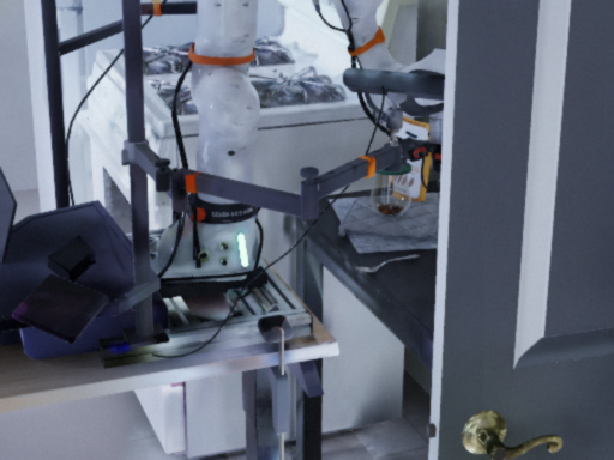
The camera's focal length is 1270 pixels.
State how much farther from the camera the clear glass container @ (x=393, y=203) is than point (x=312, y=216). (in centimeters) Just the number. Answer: 97
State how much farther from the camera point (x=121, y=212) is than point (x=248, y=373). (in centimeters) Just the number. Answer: 72
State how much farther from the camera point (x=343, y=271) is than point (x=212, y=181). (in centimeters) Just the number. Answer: 86
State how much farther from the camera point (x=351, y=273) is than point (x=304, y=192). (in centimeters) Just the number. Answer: 88
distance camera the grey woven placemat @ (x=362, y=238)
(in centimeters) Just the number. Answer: 272
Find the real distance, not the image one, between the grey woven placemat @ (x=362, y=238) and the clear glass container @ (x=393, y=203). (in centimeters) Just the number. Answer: 12
